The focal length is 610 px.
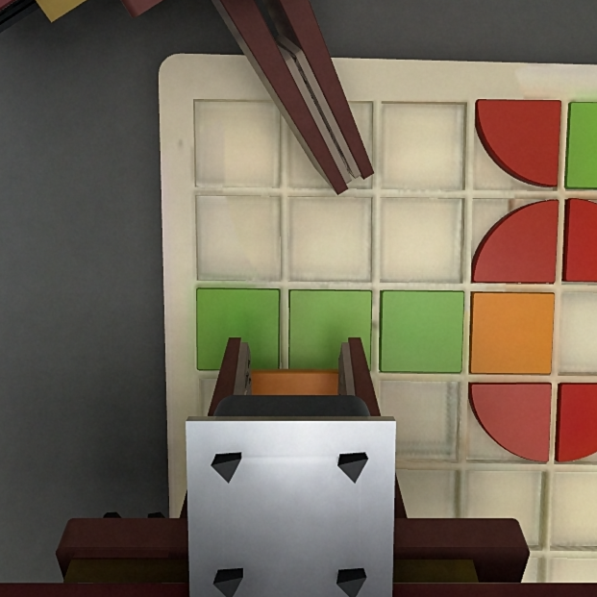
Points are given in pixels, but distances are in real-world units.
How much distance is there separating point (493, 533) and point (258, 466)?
0.169ft

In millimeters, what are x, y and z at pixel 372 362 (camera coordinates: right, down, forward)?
(23, 20, 192)

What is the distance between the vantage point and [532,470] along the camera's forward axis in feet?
0.643

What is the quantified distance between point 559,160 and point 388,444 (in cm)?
14.3

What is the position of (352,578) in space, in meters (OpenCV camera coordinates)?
(0.007, 0.036, 0.079)

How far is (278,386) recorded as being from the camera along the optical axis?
0.175 m

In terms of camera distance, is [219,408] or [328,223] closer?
[219,408]

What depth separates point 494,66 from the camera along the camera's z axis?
0.184 m

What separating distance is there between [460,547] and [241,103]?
5.54 inches

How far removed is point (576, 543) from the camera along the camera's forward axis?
0.663ft

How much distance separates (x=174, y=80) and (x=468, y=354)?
0.408 ft

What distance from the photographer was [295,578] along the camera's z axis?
0.081 meters

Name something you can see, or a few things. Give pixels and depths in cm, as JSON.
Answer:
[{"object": "orange square tile", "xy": [510, 322], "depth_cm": 19.0}, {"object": "green square tile", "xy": [424, 336], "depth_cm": 19.1}, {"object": "red quarter-circle tile", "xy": [526, 226], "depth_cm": 18.8}]

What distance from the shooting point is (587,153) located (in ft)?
0.610

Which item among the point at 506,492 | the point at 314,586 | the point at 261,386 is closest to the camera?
the point at 314,586

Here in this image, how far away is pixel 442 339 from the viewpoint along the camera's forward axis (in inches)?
7.51

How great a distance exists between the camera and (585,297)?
0.195 metres

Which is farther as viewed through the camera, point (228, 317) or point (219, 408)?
point (228, 317)
